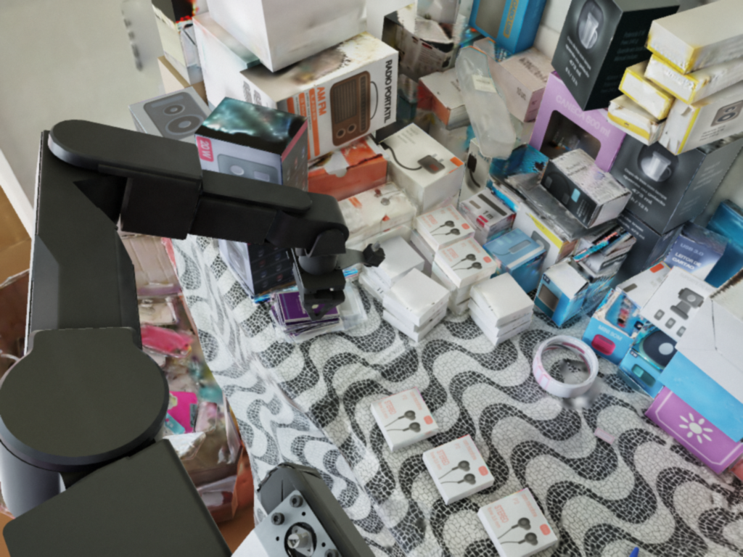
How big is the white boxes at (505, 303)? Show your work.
True size ~ 7.9 cm
Opposite edges: (487, 280), (516, 318)
Size in the image = sqrt((516 - 487)**2 + (318 - 280)**2) = 48 px
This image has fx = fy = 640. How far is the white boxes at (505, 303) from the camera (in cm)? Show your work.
Distance from the camera = focal length * true size / size in the image = 640 * 7.9 / 48 = 105.3 cm
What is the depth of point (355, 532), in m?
0.383
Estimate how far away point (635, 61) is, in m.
0.921
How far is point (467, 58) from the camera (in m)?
1.148
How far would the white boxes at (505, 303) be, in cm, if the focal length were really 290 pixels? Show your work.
Distance from the camera = focal length * true size / size in the image = 290 * 7.9 / 48 = 47.7 cm
